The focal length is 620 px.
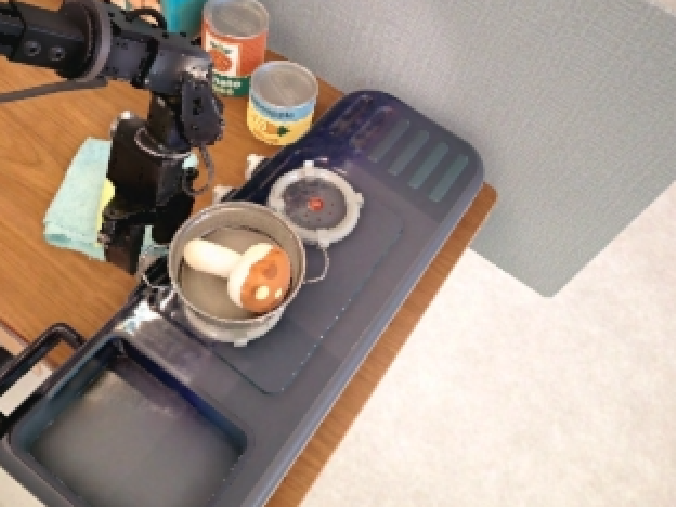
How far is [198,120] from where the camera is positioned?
423 millimetres

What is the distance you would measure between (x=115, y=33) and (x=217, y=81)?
11.48 inches

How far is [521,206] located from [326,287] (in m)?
0.274

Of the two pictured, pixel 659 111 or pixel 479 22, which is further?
pixel 479 22

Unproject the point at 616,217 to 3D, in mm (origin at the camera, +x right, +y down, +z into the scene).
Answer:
(276, -36, 603)

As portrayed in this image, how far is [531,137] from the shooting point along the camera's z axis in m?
0.594

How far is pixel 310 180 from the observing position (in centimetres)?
55.4

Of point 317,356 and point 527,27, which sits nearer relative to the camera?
point 317,356

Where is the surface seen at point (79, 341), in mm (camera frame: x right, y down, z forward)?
(-184, 62, 450)

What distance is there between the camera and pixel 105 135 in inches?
23.46

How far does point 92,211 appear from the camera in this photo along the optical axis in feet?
1.781

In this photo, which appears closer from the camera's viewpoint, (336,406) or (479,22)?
(336,406)

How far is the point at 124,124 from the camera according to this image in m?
0.447

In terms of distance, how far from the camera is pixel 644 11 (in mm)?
455

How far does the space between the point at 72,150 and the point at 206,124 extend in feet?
0.710

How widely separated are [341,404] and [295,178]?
0.196m

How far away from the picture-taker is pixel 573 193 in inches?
24.14

